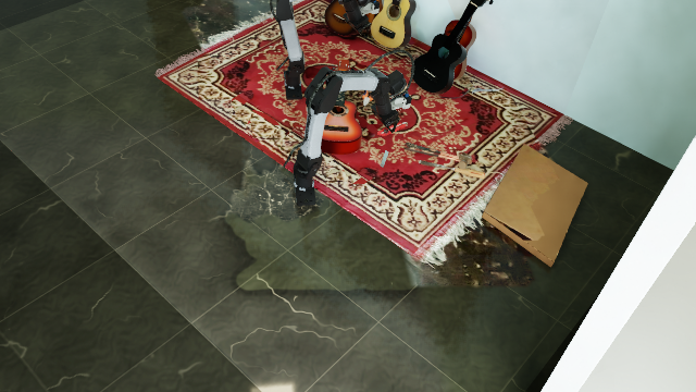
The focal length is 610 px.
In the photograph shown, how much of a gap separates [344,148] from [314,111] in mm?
387

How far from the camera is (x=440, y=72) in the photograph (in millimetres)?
2644

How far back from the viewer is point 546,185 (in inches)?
91.08

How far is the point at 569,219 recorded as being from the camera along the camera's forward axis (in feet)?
7.211

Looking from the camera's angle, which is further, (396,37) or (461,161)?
(396,37)

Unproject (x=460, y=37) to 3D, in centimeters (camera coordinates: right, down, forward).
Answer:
(48.9, -68.8, 266.5)

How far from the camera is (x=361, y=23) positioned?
2458 mm

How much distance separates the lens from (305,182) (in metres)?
2.210

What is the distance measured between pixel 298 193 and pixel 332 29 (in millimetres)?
1114

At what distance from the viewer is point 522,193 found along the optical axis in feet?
7.456

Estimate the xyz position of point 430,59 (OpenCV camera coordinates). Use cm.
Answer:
(35.8, -59.5, 267.4)

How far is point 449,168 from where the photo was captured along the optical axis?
2371mm

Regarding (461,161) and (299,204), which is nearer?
(299,204)

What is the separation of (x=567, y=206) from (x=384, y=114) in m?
0.748

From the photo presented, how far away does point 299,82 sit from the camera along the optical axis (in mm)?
2664

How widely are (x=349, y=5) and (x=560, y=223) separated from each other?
114.8cm

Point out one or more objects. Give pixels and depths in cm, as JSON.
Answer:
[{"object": "black guitar", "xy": [445, 48], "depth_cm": 269.1}, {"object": "brown cardboard box", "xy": [544, 219], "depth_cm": 218.8}, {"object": "wood handled chisel", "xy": [469, 171], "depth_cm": 234.6}, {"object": "pale yellow small guitar", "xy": [395, 28], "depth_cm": 287.7}]

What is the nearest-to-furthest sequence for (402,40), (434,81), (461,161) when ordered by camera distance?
(461,161)
(434,81)
(402,40)
